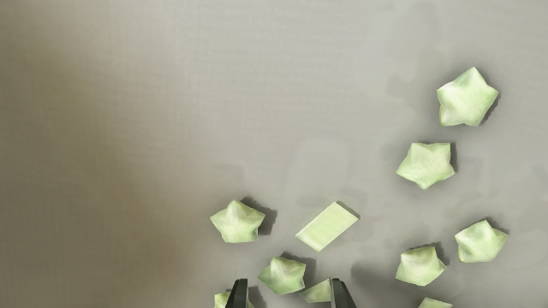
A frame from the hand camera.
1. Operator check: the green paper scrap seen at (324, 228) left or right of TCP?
right
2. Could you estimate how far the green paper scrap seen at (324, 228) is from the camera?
~5.1in
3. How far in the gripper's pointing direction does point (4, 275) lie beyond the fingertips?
~0.4in
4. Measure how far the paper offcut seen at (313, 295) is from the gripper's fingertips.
~0.7in
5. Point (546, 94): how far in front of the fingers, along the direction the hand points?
~0.6in
